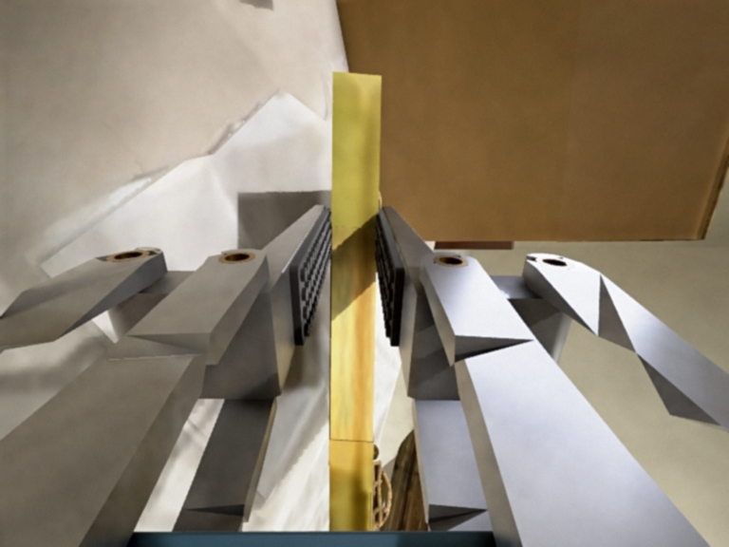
What's the distance from my viewpoint to the surface at (x=354, y=320)? 5.1 inches.
What's the distance from my viewpoint to the surface at (x=537, y=70)? 10.1 inches.
What's the distance from my viewpoint to the surface at (x=434, y=222)? 14.5 inches.
What's the distance from my viewpoint to the surface at (x=346, y=83)? 4.8 inches.
